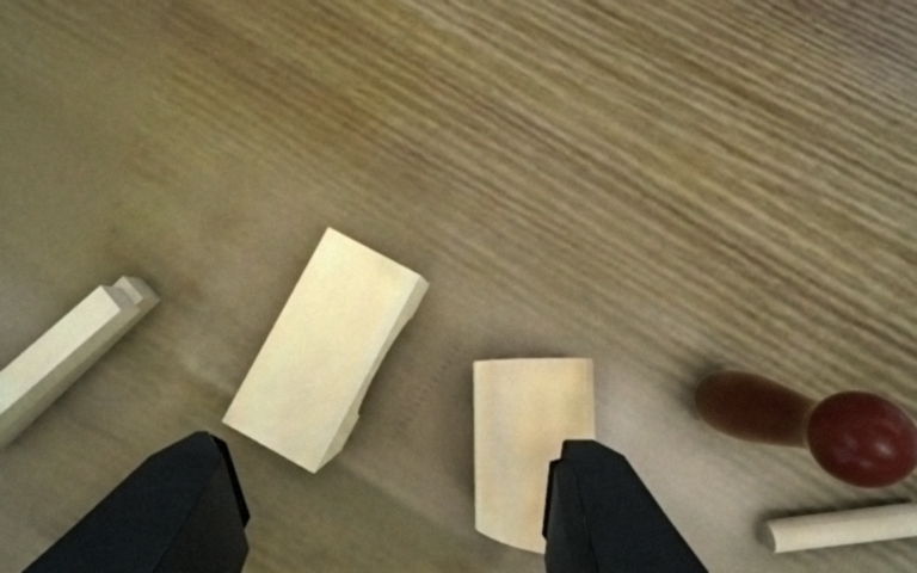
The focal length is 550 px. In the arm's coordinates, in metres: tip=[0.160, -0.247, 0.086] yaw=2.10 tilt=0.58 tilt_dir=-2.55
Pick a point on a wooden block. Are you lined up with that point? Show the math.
Wooden block: at (302, 417)
Where the gripper would land: (434, 411)
Error right in the image ≈ -0.033 m
Error up in the image ≈ 0.002 m
Image right, in the arm's axes = (cos(yaw), sin(yaw)) = (cos(2.10), sin(2.10)) = (-0.505, 0.863)
Image up, in the arm's axes = (-sin(yaw), cos(yaw)) = (-0.863, -0.505)
Move = error right · image right + error up · image up = -0.033 · (-0.505, 0.863) + 0.002 · (-0.863, -0.505) = (0.015, -0.029) m
Target = tip + move = (0.160, -0.247) + (0.015, -0.029) = (0.175, -0.276) m
Distance to move = √(0.015² + (-0.029)²) = 0.033 m
Lined up (within 0.02 m)? 0.033 ≥ 0.02, so no
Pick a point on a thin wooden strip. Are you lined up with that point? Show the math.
Thin wooden strip: at (59, 363)
Where the gripper would land: (434, 411)
Error right in the image ≈ -0.108 m
Error up in the image ≈ 0.016 m
Image right, in the arm's axes = (cos(yaw), sin(yaw)) = (cos(2.10), sin(2.10)) = (-0.505, 0.863)
Image up, in the arm's axes = (-sin(yaw), cos(yaw)) = (-0.863, -0.505)
Move = error right · image right + error up · image up = -0.108 · (-0.505, 0.863) + 0.016 · (-0.863, -0.505) = (0.041, -0.101) m
Target = tip + move = (0.160, -0.247) + (0.041, -0.101) = (0.201, -0.348) m
Distance to move = √(0.041² + (-0.101)²) = 0.109 m
Lined up (within 0.02 m)? 0.109 ≥ 0.02, so no
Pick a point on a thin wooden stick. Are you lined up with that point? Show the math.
Thin wooden stick: at (816, 527)
Where the gripper would land: (434, 411)
Error right in the image ≈ 0.111 m
Error up in the image ≈ -0.032 m
Image right, in the arm's axes = (cos(yaw), sin(yaw)) = (cos(2.10), sin(2.10)) = (-0.505, 0.863)
Image up, in the arm's axes = (-sin(yaw), cos(yaw)) = (-0.863, -0.505)
Move = error right · image right + error up · image up = 0.111 · (-0.505, 0.863) + (-0.032) · (-0.863, -0.505) = (-0.028, 0.112) m
Target = tip + move = (0.160, -0.247) + (-0.028, 0.112) = (0.132, -0.135) m
Distance to move = √((-0.028)² + 0.112²) = 0.115 m
Lined up (within 0.02 m)? 0.115 ≥ 0.02, so no
